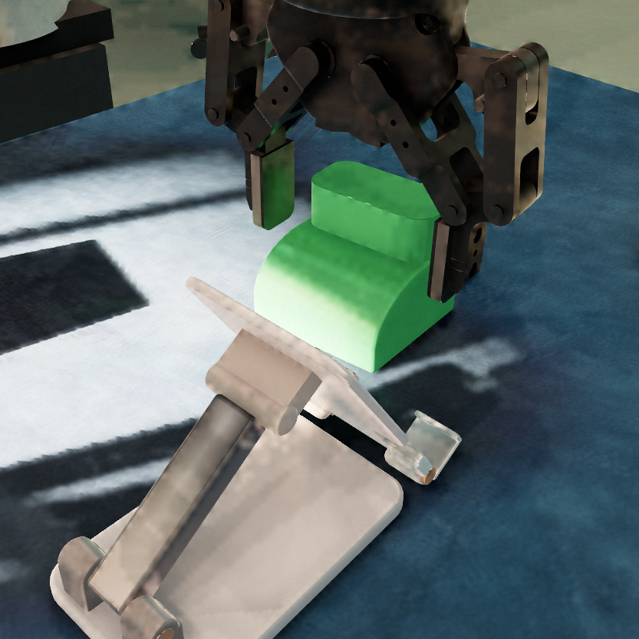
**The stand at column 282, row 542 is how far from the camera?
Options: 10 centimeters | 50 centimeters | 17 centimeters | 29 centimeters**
29 centimeters

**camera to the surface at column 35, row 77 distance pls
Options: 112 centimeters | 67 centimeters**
67 centimeters

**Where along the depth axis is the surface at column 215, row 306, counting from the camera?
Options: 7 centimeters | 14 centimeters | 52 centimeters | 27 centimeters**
27 centimeters

